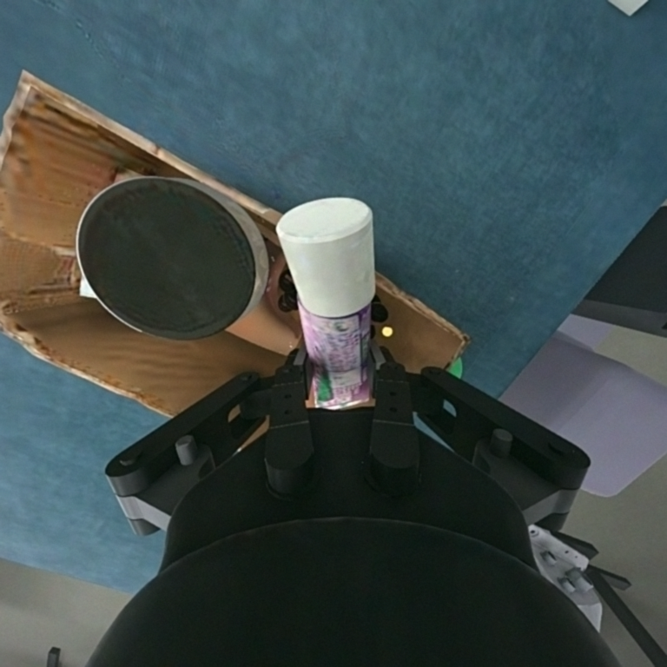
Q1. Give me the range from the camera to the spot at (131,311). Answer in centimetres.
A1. 9.9

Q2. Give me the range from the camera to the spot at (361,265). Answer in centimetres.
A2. 8.2

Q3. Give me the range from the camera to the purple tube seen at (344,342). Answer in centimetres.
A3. 11.1

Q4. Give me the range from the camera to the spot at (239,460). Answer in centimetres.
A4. 6.7

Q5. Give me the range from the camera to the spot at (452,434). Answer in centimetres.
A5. 9.4

